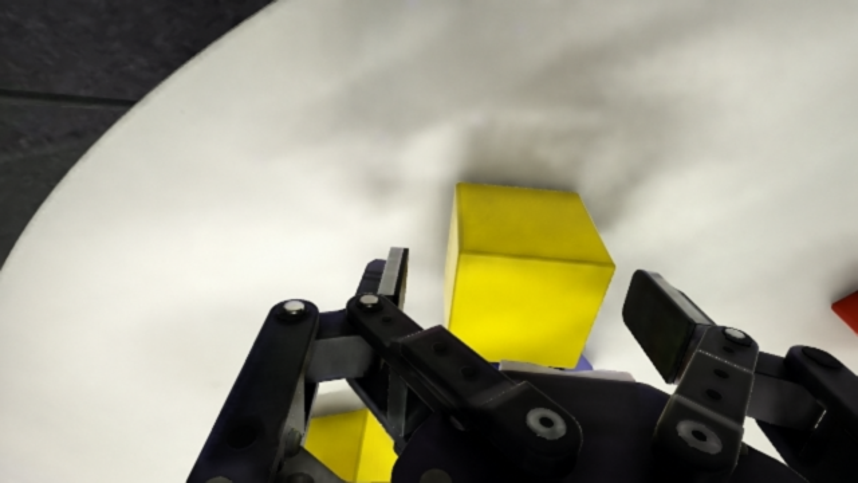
Looking at the image, is the surface at (115, 313) situated on the gripper's left or right?
left

Would the surface at (258, 307) remain out ahead of the end effector after it moves 10 mm forward? (yes/no)
Yes.

How far is it, along the gripper's heading, from the fingertips to the surface at (115, 313) (mm)?
33

Compute the lateral displacement of the surface at (115, 306) from the center of the fingertips. (in mm)
left: 196

